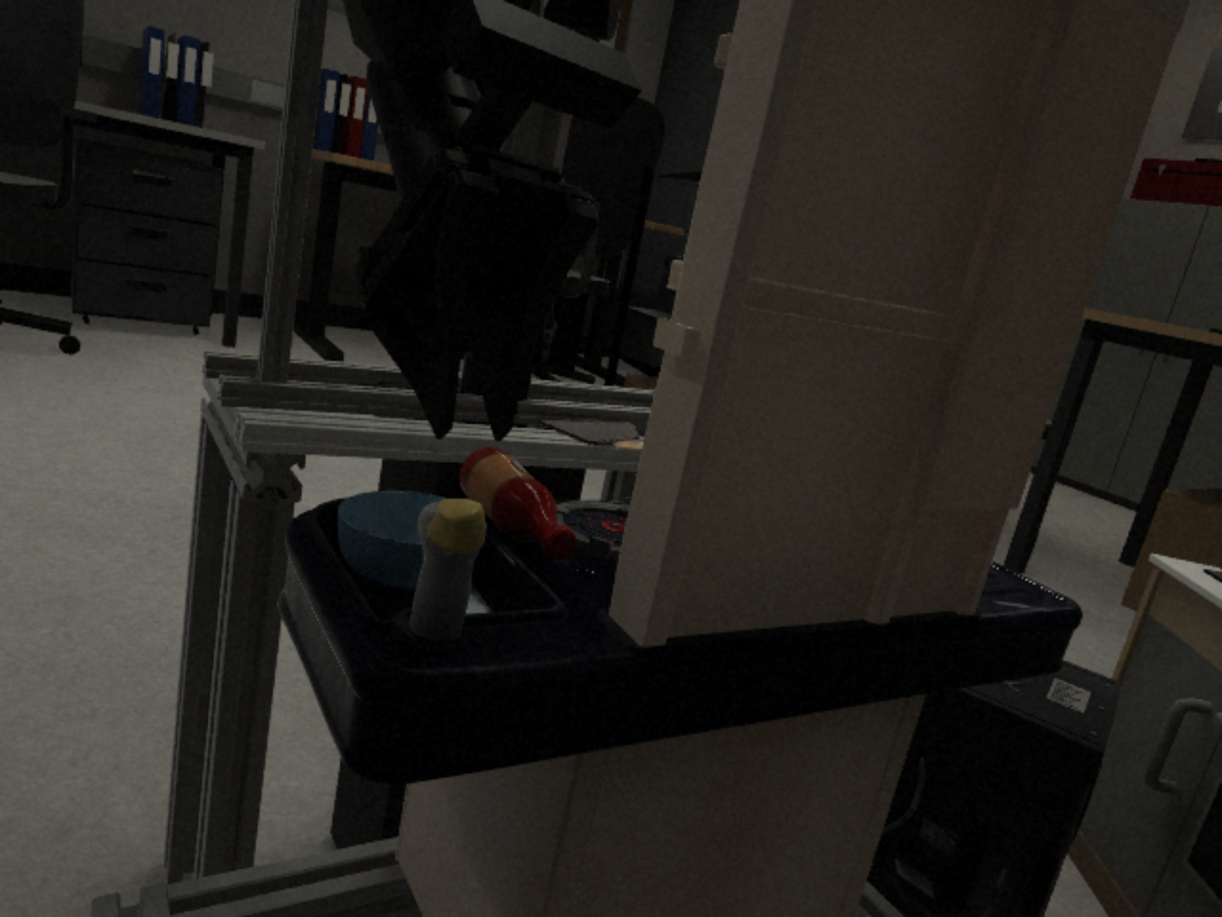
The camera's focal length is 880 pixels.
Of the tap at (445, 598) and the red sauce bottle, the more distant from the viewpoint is the red sauce bottle.
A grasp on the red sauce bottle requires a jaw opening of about three centimetres.
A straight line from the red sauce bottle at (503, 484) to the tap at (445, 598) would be thirteen centimetres long.
